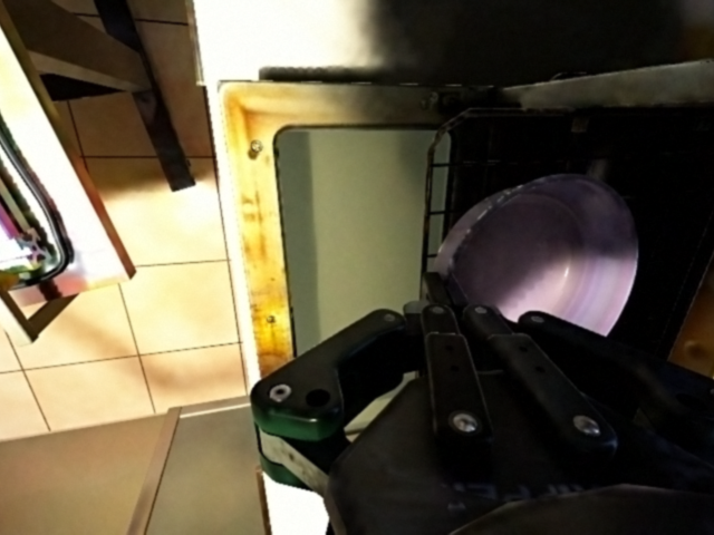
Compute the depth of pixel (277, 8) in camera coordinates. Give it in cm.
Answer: Approx. 26.4 cm.
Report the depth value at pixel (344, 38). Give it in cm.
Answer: Approx. 28.2 cm.
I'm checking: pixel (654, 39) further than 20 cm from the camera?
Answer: Yes.
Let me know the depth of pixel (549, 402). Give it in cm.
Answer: Approx. 7.7 cm.
